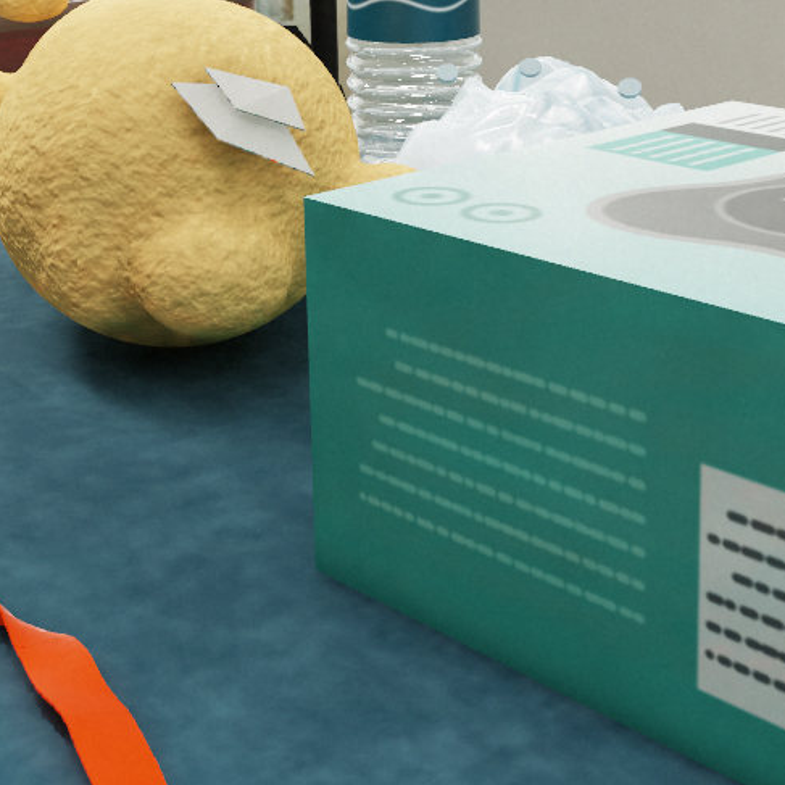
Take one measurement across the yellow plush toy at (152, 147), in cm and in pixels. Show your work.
Real size ≈ 12.2 cm
Edges: (48, 29), (292, 306)
Apparent size = sqrt((292 - 48)^2 + (306 - 29)^2) = 369 px
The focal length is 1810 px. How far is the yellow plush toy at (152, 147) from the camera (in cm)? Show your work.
Depth = focal length * real size / apparent size = 1810 * 12.2 / 369 = 59.8 cm
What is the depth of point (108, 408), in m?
0.562
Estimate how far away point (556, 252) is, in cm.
37.4
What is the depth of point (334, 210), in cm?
41.8
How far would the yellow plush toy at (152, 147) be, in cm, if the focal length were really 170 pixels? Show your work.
Depth = focal length * real size / apparent size = 170 * 12.2 / 369 = 5.6 cm
